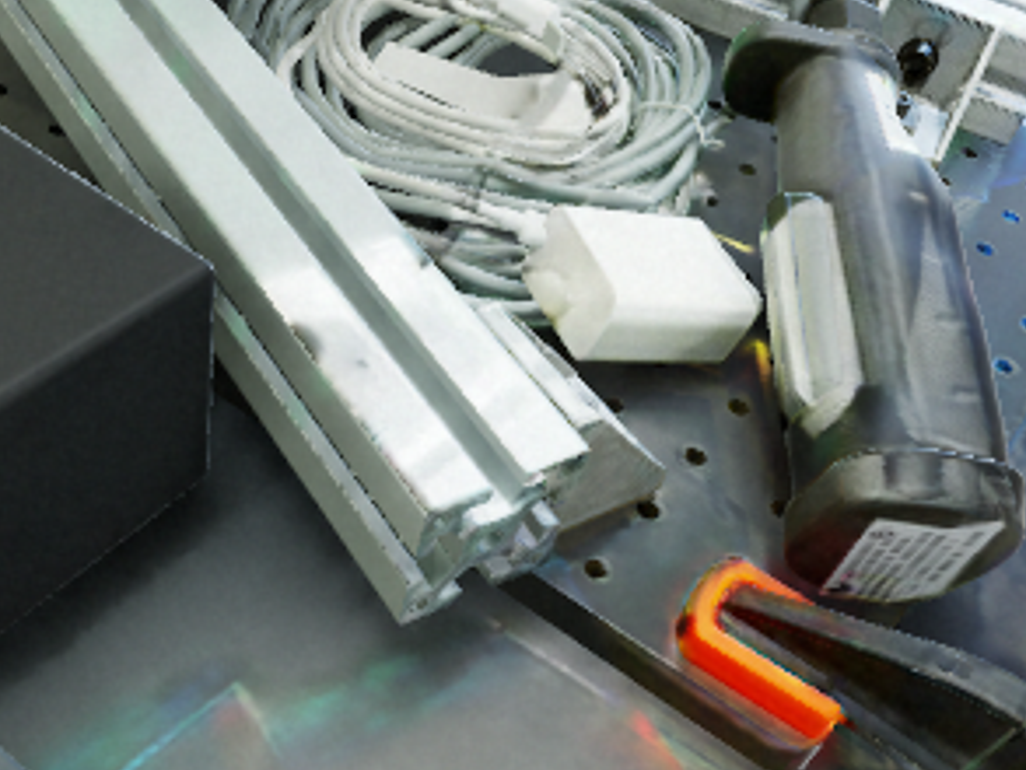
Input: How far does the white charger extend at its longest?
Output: 6.2 cm
